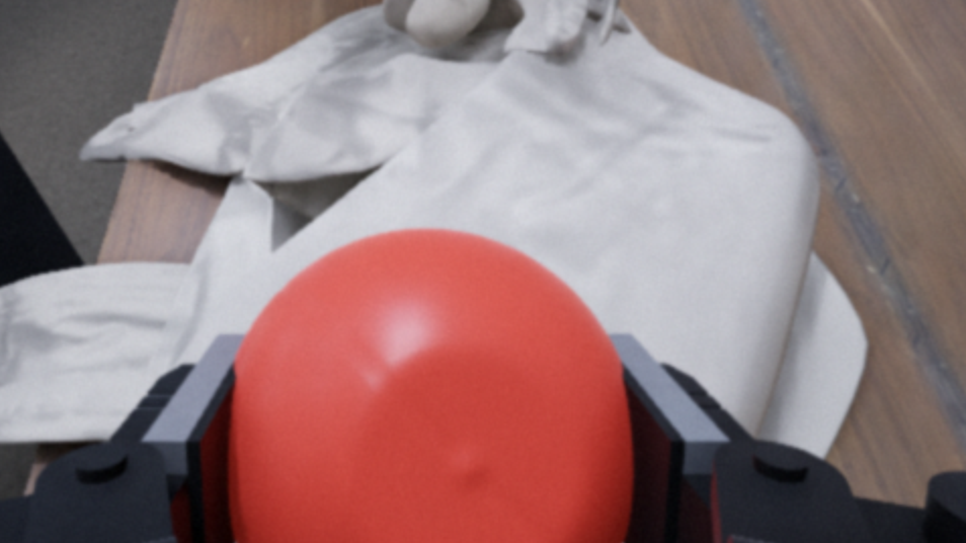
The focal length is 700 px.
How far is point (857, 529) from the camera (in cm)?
6.1
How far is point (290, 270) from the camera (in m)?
0.306
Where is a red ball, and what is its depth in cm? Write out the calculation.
Pixel: (501, 444)
Edge pixels: (228, 451), (631, 451)
Apparent size = 631 − 228 = 403 px
Real size ≈ 5.0 cm
Distance = focal length × real size / apparent size = 700 × 5.0 / 403 = 8.7 cm
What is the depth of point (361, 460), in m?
0.079
